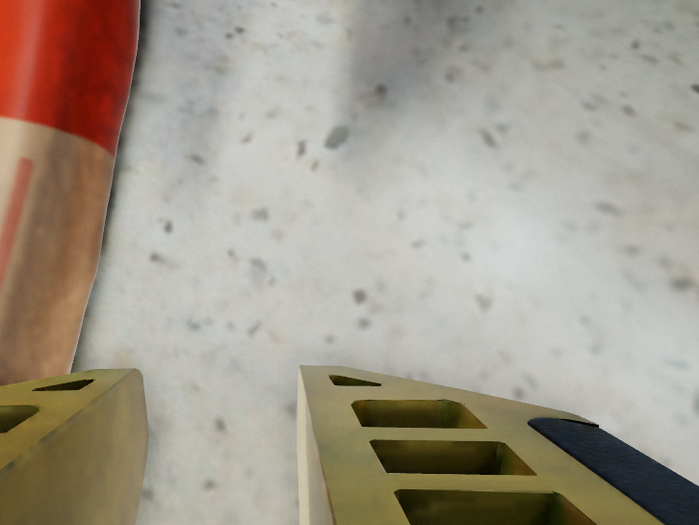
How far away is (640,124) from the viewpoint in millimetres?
123

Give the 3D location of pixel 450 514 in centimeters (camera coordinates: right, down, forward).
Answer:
(0.7, 1.7, 4.5)

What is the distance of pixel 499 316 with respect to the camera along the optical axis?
109 mm

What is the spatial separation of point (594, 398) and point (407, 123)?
0.055m

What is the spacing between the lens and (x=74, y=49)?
10.6cm

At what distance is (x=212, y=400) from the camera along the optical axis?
10.1 centimetres

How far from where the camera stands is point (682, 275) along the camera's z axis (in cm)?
11.4

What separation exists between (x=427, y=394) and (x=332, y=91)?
0.227ft

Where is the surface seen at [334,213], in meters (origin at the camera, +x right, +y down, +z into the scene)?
(-0.003, -0.008, 0.113)

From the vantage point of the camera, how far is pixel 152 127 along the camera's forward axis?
0.383ft

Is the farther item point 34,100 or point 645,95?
point 645,95

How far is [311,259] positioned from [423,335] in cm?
2.2

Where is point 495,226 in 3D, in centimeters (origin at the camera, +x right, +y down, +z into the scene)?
(2.4, -0.6, 11.4)

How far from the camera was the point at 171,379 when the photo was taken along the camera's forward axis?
0.102 metres

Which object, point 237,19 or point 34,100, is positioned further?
point 237,19

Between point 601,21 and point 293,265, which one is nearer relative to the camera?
point 293,265

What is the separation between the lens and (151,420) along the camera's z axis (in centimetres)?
9.9

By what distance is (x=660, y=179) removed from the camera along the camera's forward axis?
12.0 centimetres

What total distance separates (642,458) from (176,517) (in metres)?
0.068

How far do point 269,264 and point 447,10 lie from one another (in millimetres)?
61

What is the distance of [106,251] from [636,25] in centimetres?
10.6
